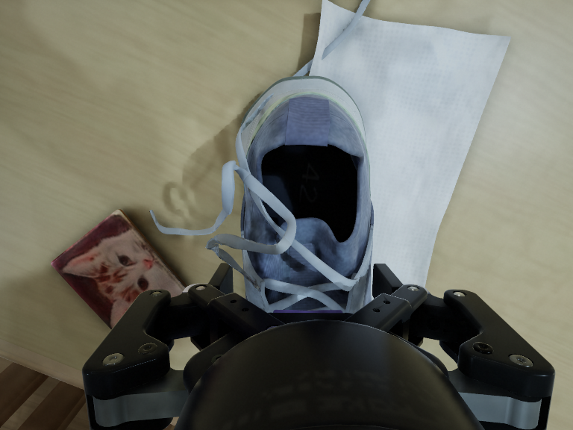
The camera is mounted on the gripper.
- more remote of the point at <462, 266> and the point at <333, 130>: The point at <462, 266>
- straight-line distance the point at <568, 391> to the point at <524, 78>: 280 millimeters
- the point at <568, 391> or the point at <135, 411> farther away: The point at <568, 391>
